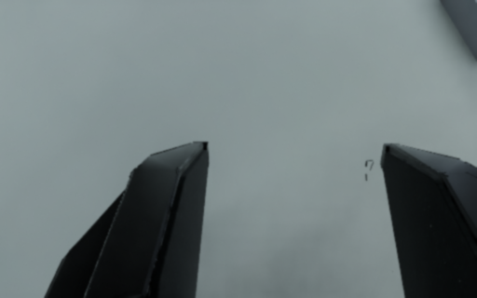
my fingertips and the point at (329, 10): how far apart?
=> approximately 5.0 in
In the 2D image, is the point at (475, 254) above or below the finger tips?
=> below
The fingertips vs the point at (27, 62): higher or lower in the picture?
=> lower
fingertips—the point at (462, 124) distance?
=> approximately 4.7 in
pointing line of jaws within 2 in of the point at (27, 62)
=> no
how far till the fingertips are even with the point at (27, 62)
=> approximately 3.8 in
